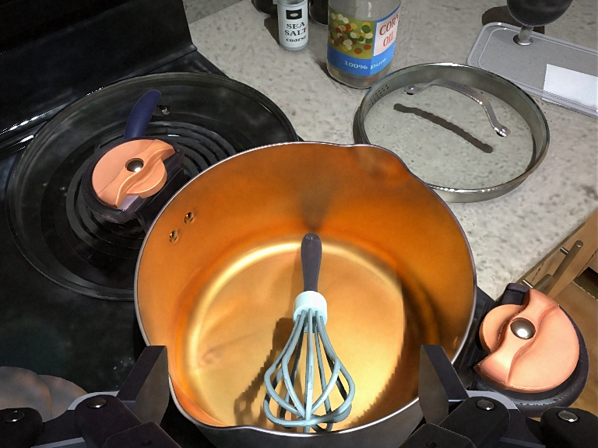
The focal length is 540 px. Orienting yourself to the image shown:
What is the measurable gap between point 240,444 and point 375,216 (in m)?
0.220

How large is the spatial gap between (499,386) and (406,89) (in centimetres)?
45.8

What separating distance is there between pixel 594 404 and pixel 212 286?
1.235m

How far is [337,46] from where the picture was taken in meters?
0.700

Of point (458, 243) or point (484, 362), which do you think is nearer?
point (484, 362)

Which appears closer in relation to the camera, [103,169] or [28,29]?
[103,169]

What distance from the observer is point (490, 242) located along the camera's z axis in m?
0.584

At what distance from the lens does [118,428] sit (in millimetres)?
126

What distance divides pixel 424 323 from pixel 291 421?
20.5 cm

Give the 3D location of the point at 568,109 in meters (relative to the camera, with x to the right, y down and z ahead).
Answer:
(0.355, -0.152, 0.709)

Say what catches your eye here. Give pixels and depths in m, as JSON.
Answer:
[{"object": "clear glass lid", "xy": [482, 134], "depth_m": 0.617}, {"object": "whisk", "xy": [314, 306], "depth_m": 0.376}, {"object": "salt shaker", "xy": [297, 21], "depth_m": 0.754}]

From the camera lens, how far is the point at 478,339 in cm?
31.2

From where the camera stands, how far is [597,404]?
52.49 inches

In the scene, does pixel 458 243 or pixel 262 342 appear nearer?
pixel 458 243

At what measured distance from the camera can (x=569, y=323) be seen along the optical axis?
0.996 ft

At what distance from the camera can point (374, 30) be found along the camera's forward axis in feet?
2.172

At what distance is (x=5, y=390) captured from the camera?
224 millimetres

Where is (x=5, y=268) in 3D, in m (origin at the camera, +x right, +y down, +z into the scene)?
(-0.286, 0.044, 0.524)
